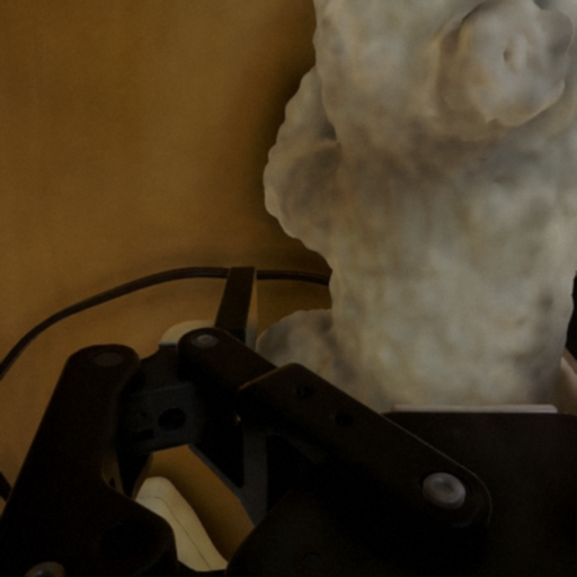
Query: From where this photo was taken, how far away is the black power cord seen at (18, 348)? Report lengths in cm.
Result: The depth is 17.4 centimetres.
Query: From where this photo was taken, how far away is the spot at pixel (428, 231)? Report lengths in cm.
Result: The depth is 11.8 centimetres.
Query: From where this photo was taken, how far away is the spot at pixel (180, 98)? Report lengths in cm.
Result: The depth is 17.9 centimetres.
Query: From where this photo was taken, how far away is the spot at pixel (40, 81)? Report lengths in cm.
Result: The depth is 17.8 centimetres.
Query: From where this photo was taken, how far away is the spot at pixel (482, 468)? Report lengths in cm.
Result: The depth is 8.5 centimetres.
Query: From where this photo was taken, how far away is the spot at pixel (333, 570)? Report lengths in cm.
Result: The depth is 6.9 centimetres.
